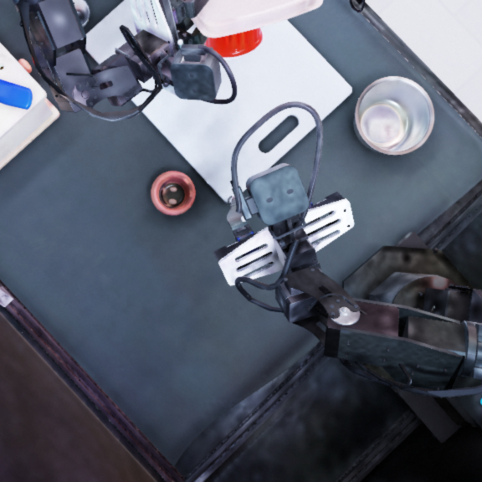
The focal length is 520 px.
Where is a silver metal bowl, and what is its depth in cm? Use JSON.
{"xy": [401, 113], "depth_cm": 84.0}
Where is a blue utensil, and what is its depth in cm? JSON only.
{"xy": [19, 96], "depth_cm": 71.6}
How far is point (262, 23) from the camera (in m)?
0.587
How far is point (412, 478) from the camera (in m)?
0.741
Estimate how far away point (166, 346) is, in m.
0.825
